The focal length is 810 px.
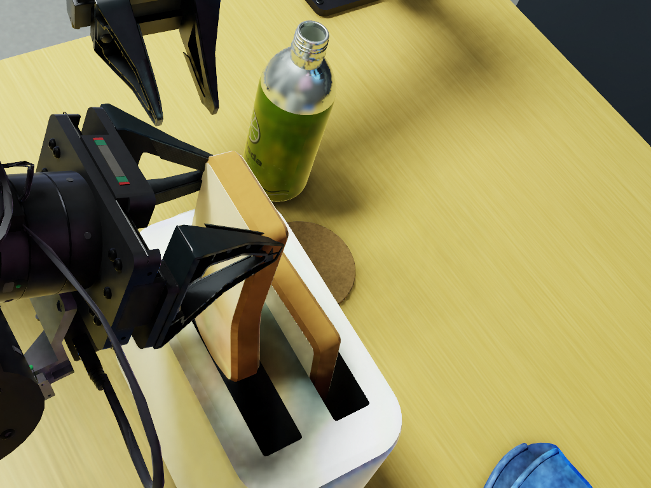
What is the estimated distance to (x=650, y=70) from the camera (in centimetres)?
139.0

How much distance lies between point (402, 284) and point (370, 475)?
0.272 meters

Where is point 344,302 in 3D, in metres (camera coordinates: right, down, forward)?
(0.018, 0.055, 0.767)

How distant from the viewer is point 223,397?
1.676ft

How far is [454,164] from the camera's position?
89.3 cm

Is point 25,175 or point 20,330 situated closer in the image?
point 25,175

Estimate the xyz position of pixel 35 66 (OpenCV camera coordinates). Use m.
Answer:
(-0.299, -0.184, 0.836)

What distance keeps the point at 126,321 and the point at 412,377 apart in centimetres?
41.6

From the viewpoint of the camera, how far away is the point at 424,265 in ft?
2.659

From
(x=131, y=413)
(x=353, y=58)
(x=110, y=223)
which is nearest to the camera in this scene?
(x=110, y=223)

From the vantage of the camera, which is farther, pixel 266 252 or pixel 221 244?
pixel 266 252

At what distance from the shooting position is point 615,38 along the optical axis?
142.1cm

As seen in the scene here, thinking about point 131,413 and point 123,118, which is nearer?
point 123,118

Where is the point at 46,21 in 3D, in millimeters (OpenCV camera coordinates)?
(-649, -516, 1880)

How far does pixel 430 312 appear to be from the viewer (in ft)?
2.565

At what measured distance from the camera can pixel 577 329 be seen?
810 mm

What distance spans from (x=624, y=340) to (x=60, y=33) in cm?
151.4

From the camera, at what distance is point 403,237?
823 millimetres

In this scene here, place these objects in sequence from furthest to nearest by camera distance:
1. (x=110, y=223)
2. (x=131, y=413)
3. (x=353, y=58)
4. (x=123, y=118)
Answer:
(x=353, y=58) → (x=131, y=413) → (x=123, y=118) → (x=110, y=223)

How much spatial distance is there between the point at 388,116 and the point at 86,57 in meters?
0.333

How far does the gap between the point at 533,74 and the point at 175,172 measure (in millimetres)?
475

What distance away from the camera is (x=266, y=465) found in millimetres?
493

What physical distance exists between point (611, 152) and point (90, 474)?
26.86 inches
